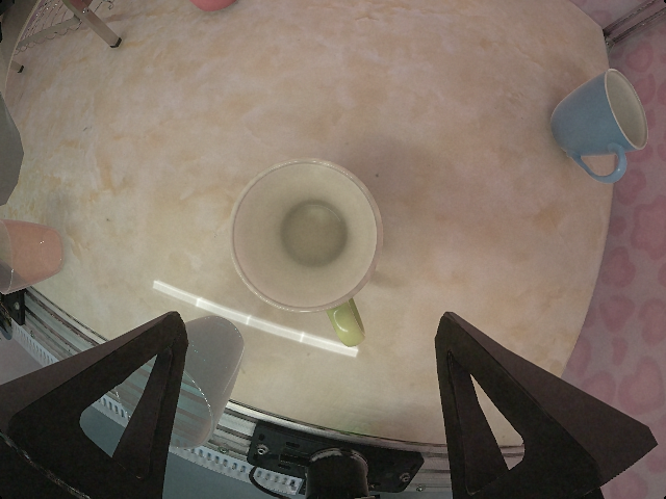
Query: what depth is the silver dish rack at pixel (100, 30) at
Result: Maybe 18.3 cm.
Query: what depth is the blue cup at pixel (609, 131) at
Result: Maybe 15.4 cm.
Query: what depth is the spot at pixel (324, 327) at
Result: Maybe 25.5 cm.
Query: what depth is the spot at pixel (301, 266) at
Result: Maybe 23.4 cm.
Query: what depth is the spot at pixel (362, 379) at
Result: Maybe 25.9 cm.
